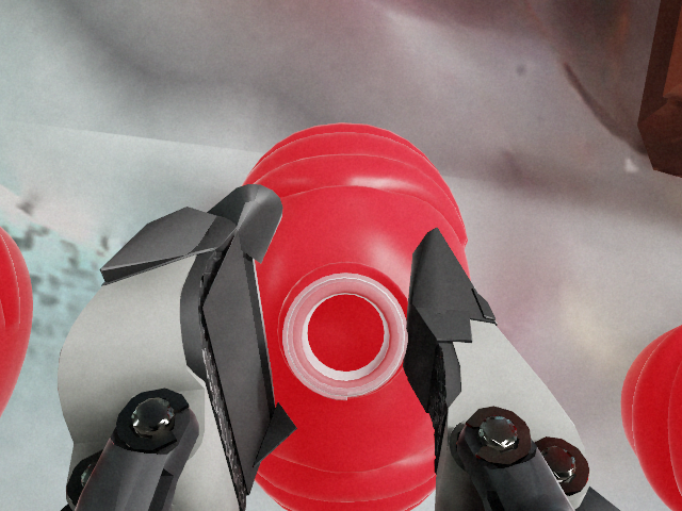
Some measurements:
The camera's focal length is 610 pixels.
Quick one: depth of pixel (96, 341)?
8.3 cm
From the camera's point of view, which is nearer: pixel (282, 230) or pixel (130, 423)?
pixel (130, 423)
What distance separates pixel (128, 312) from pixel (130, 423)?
1.6 cm
